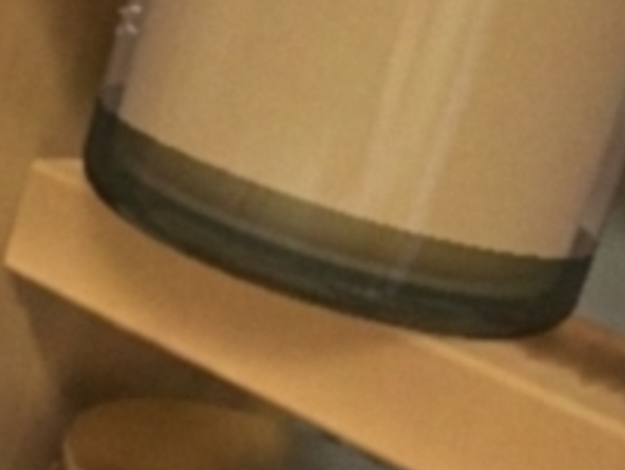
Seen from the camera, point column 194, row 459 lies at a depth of 14.5 cm.
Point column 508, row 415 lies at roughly 11.1 cm from the camera.
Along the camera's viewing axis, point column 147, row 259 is 12.7 cm out.
